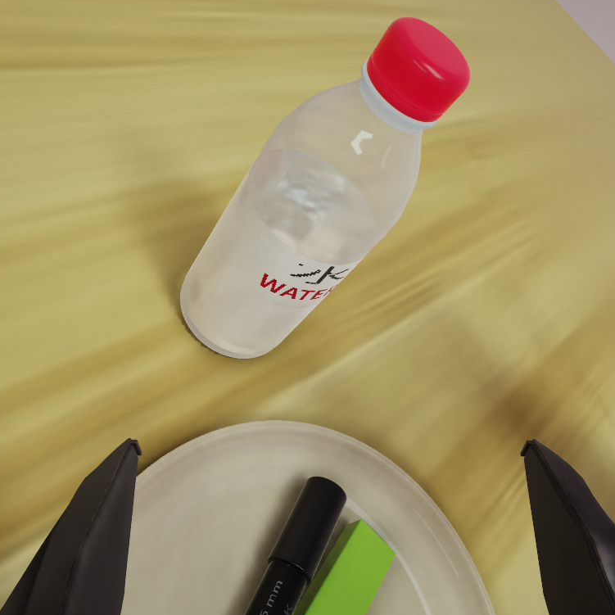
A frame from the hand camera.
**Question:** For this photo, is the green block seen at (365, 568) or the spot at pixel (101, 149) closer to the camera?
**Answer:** green block seen at (365, 568)

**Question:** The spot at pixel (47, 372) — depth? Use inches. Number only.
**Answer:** 9.2

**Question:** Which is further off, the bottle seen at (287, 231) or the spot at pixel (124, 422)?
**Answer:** spot at pixel (124, 422)

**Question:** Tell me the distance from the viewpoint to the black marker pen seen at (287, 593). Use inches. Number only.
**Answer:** 8.3

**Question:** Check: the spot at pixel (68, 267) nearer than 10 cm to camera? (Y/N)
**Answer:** N.

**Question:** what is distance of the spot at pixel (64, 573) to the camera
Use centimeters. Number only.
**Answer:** 8.9

